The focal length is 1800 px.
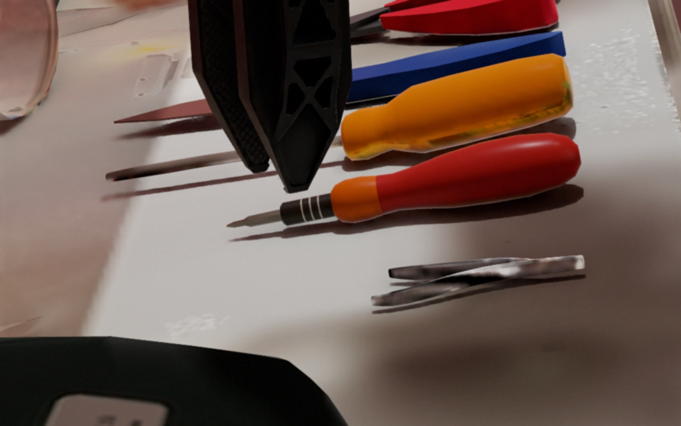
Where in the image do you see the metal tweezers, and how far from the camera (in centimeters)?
(449,276), 60.4 centimeters

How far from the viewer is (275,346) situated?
599mm

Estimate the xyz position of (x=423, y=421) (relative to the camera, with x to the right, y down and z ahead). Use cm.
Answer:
(2.5, 6.3, 53.9)

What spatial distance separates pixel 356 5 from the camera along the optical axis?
2.953ft

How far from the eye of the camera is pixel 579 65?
0.77m

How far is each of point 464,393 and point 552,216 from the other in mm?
117

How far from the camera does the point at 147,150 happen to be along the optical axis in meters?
0.78

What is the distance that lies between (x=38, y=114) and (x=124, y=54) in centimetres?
7.3

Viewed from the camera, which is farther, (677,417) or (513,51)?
(513,51)

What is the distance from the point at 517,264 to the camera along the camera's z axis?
0.60 meters

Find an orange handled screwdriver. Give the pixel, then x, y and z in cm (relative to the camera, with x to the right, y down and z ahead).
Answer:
(500, 93), at (6.2, -4.6, 69.9)

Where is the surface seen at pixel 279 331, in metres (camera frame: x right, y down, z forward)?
(-0.021, 0.040, 0.608)

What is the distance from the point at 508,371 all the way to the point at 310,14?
6.47 inches

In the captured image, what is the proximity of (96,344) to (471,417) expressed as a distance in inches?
9.12

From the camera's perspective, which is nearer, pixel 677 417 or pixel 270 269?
pixel 677 417

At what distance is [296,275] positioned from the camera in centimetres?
64.3

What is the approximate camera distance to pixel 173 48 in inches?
35.26

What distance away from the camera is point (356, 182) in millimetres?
665

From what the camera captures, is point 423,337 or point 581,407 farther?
point 423,337
